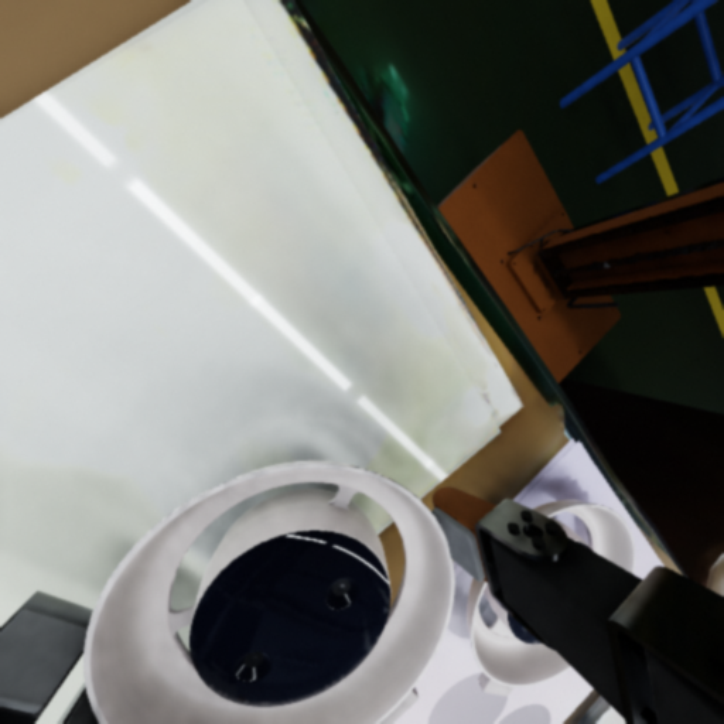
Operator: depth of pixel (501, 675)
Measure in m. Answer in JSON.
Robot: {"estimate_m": 0.179}
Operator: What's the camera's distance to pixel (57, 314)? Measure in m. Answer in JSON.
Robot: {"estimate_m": 0.111}
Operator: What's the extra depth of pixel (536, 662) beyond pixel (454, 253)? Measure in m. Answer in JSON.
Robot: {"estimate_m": 0.033}
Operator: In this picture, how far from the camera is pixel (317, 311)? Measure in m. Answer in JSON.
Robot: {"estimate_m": 0.135}
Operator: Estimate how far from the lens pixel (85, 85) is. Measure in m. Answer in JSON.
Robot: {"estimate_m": 0.101}
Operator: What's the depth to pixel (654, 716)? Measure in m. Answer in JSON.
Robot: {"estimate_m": 0.061}
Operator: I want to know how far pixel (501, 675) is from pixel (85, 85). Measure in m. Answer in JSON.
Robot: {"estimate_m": 0.410}
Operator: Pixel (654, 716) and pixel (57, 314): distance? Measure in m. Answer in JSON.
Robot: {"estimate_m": 0.242}
